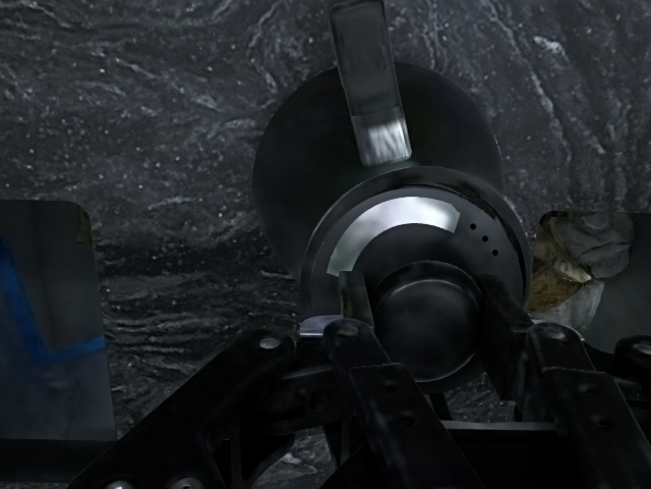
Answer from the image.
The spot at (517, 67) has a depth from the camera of 32.3 centimeters.
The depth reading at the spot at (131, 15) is 31.3 centimeters.
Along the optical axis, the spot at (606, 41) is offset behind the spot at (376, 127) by 12.8 centimeters.
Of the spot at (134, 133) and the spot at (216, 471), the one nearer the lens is the spot at (216, 471).
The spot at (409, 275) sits 15.0 centimeters from the camera.
